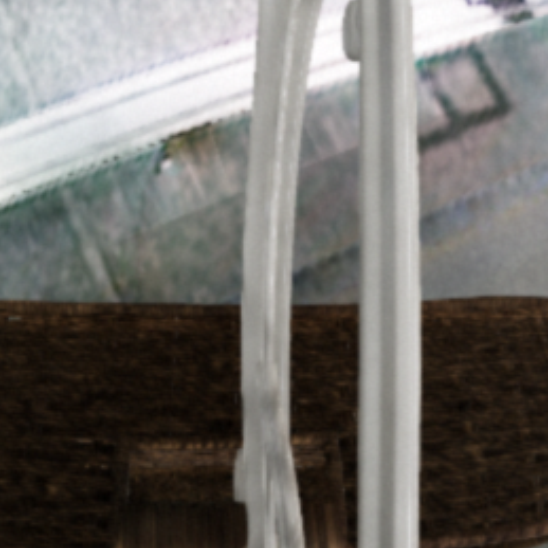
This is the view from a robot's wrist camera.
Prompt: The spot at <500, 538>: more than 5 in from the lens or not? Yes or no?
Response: yes

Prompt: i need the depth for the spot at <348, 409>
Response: 273 mm

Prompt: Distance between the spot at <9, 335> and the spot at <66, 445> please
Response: 56 mm

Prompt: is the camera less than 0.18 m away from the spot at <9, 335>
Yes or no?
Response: no

